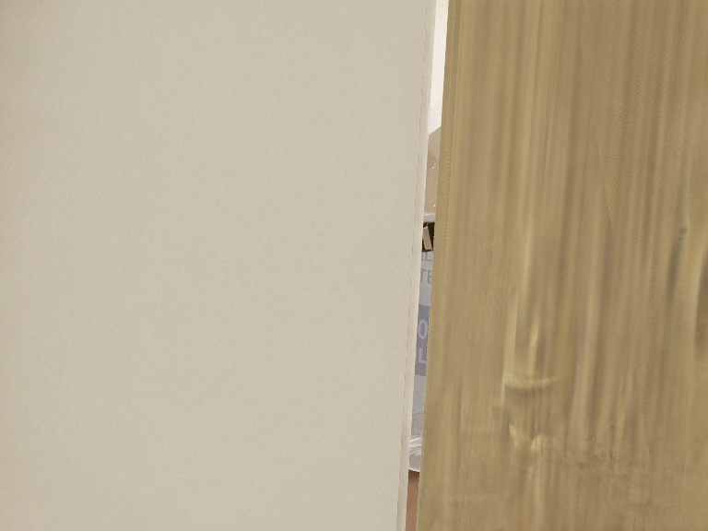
3D dist pixel (45, 487) to pixel (424, 5): 1.4 ft
3D dist pixel (702, 464) to pixel (700, 39): 0.8 ft
3D dist pixel (696, 335) to pixel (259, 390): 1.0 ft
farther item, pixel (58, 213) vs pixel (700, 39): Pixel (58, 213)
pixel (702, 464) observed depth: 4.7 ft
estimated depth of pixel (424, 5): 4.7 ft
pixel (45, 487) camera distance: 5.3 ft
lens-to-pixel (696, 335) distance: 4.6 ft
